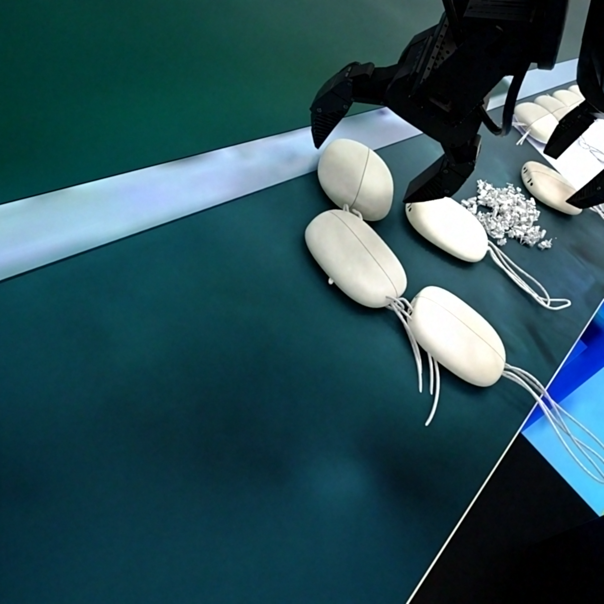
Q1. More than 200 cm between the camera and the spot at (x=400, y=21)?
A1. no

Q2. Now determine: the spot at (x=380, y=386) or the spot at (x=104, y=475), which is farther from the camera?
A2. spot at (x=380, y=386)

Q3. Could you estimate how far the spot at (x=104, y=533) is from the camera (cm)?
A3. 32.6

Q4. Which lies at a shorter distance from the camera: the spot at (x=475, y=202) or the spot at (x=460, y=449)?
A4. spot at (x=460, y=449)

